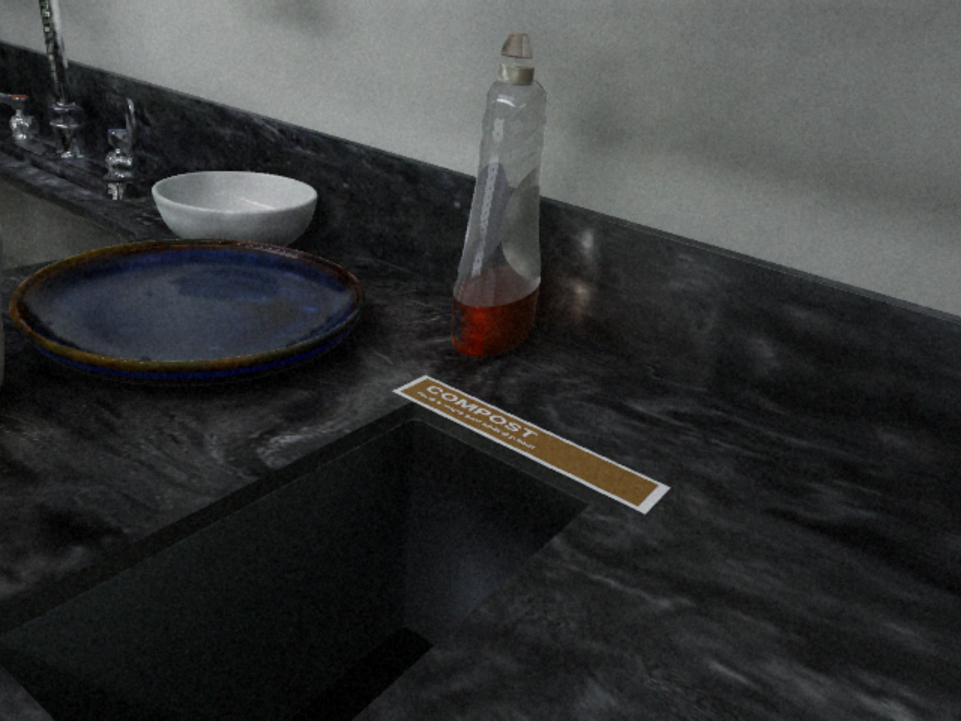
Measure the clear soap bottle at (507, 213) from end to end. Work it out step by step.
Actual size ≈ 20.2 cm
Edges: (485, 357), (531, 66)
Apparent size = √((531 - 485)² + (357 - 66)²) = 295 px
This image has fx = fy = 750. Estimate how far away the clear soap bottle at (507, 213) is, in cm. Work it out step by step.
Distance = focal length · actual size / apparent size = 750 · 20.2 / 295 = 51.4 cm
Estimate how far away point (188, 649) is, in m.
0.392
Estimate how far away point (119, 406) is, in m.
0.439
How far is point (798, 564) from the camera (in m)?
0.386
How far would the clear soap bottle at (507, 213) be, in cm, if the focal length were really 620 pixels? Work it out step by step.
Distance = focal length · actual size / apparent size = 620 · 20.2 / 295 = 42.5 cm
